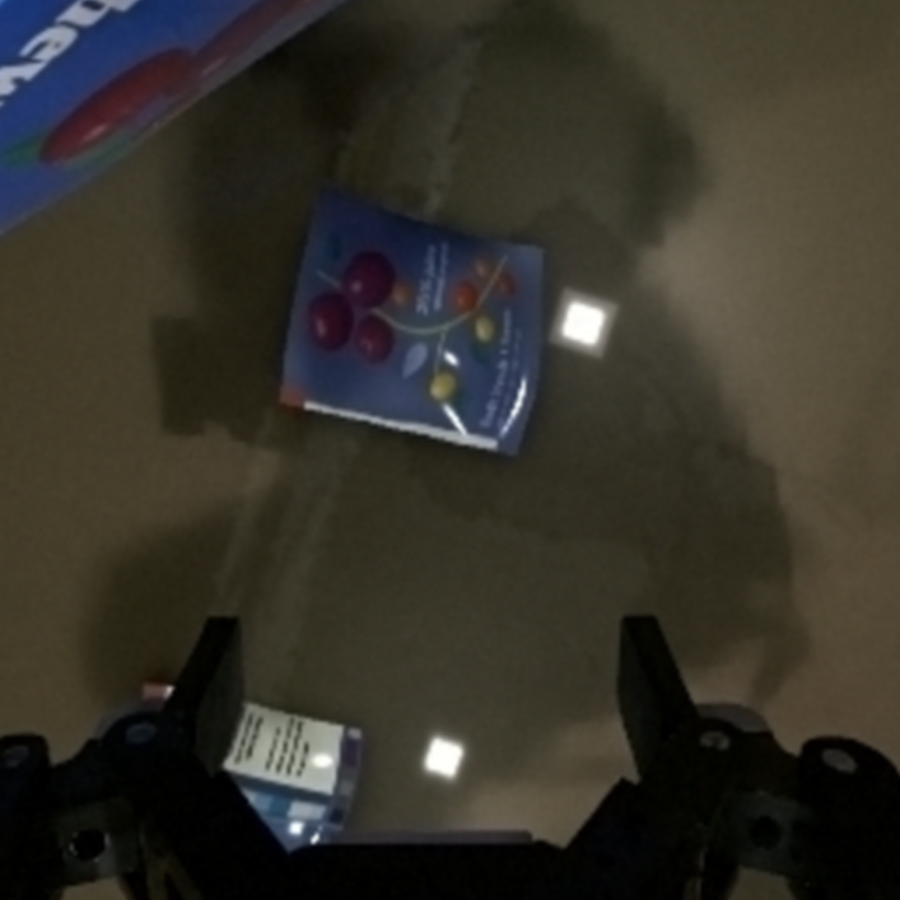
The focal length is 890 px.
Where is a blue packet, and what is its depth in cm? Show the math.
Position in the image: (414, 306)
Edge pixels: (294, 292), (538, 347)
Size in pixels = sqrt((538 - 294)^2 + (347 - 292)^2) = 250 px
Real size ≈ 7.8 cm
Depth = focal length * real size / size in pixels = 890 * 7.8 / 250 = 27.8 cm
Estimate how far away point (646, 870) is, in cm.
11.5
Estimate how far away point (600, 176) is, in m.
0.273
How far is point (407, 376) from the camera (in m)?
0.276
